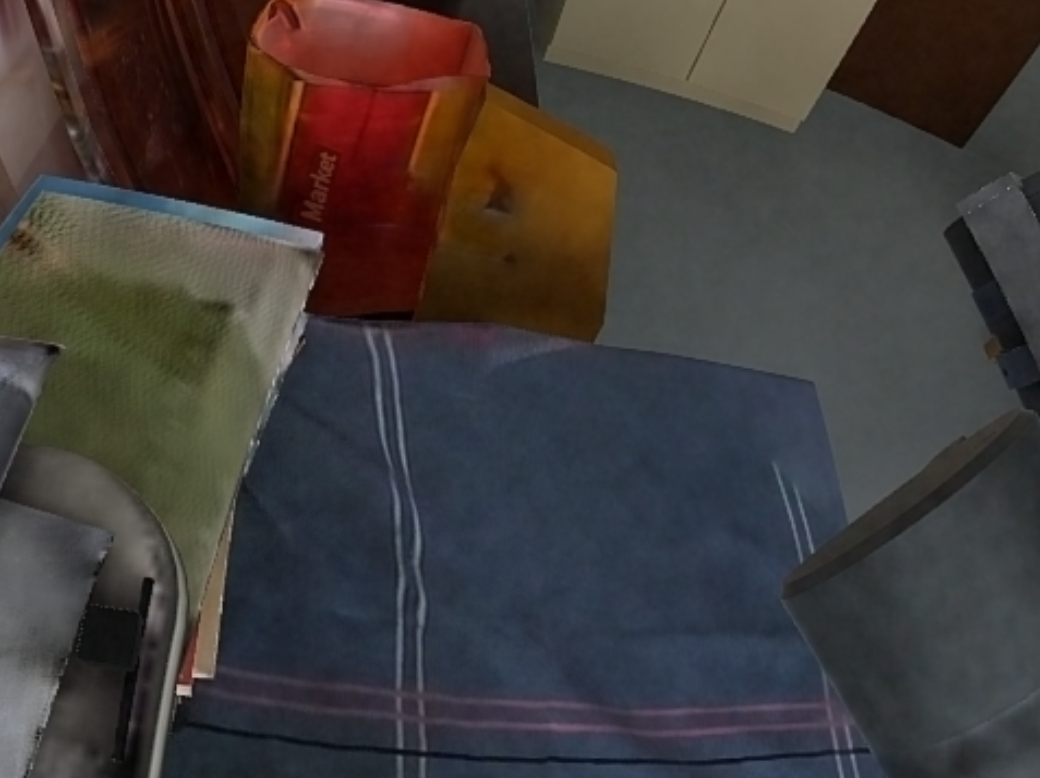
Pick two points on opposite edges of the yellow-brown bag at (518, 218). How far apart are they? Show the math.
Real size: about 17.4 cm
Endpoints: (443, 200), (610, 241)
Apparent size = sqrt((610 - 443)^2 + (241 - 200)^2) = 172 px
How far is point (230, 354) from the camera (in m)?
0.387
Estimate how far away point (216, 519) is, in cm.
34.4
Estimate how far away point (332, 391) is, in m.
0.529
